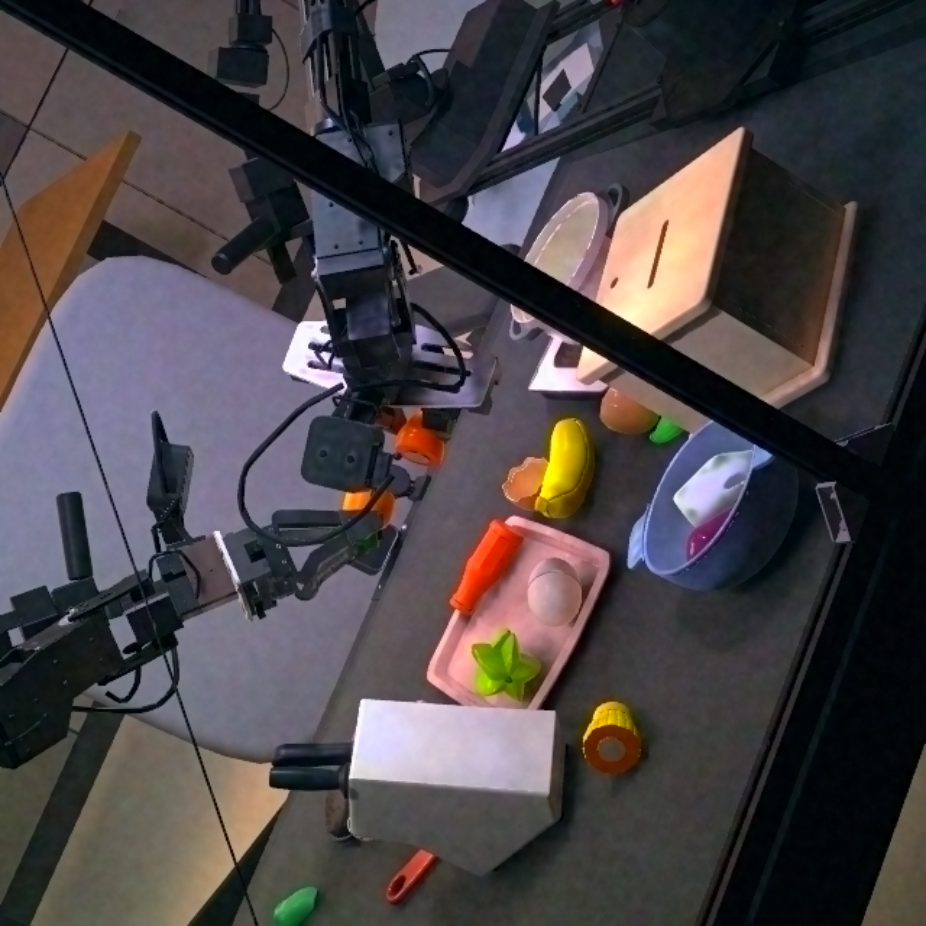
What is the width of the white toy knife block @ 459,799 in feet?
Close to 0.5 feet.
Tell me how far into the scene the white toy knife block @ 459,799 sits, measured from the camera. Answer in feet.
It's about 5.2 feet away.
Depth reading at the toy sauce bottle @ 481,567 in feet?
About 6.1 feet from the camera.
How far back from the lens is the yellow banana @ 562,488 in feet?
Somewhere near 5.9 feet.
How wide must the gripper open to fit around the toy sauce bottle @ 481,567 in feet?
About 0.1 feet.
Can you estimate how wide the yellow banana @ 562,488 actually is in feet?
Roughly 0.1 feet.
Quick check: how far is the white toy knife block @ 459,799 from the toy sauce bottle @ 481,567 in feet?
Straight line: 1.0 feet.
